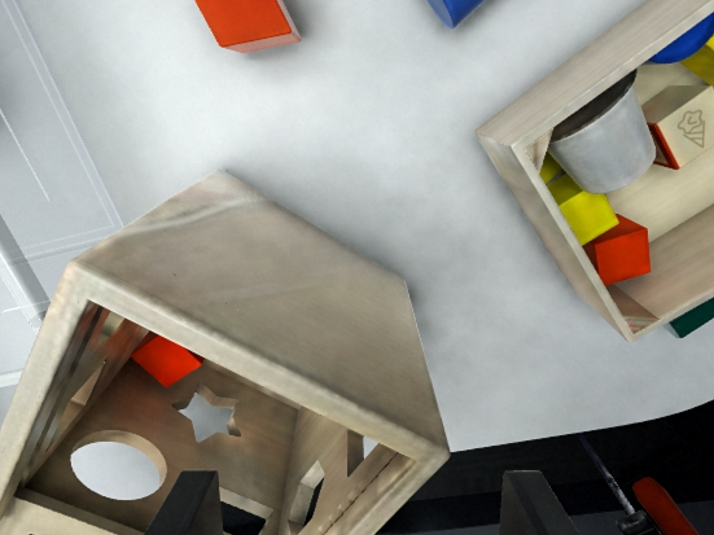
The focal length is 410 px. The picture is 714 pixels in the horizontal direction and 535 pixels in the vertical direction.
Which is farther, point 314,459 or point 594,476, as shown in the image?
point 594,476

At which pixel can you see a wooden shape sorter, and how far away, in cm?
(302,355), 14.3 cm

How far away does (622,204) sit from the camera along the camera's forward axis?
0.837ft

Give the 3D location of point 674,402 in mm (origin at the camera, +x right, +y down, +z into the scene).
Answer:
(247, 105, 325)

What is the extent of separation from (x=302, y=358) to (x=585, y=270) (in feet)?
0.49

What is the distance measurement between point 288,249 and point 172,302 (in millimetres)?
88

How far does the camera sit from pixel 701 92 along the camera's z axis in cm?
20.2

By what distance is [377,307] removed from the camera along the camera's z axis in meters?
0.21

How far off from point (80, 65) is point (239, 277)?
0.544 ft

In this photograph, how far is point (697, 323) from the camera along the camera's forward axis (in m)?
0.25

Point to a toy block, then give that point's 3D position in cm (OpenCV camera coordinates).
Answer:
[686,112], at (16.2, -7.6, 20.5)

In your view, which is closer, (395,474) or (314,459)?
(395,474)

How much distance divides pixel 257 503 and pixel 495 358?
0.608 feet

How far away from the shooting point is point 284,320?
0.504ft

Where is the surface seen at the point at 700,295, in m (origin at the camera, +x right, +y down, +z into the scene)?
(0.176, 0.015, 0.215)

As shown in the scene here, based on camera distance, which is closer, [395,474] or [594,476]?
[395,474]

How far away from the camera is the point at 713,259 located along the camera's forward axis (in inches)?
8.90

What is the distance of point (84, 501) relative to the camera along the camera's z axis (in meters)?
0.19

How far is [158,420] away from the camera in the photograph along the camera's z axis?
0.785 ft
